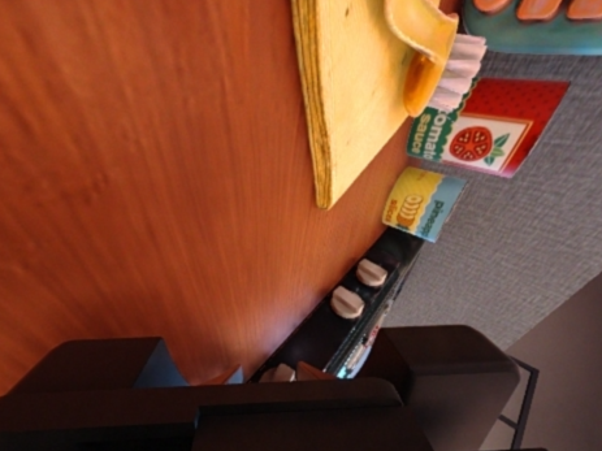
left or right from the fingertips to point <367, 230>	Right.
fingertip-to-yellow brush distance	18.2 centimetres.
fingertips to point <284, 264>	6.5 centimetres.
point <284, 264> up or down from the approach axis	Up.
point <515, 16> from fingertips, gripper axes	Right: 15.4 centimetres / up: 19.5 centimetres / forward: 8.4 centimetres.
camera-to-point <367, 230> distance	24.7 centimetres.
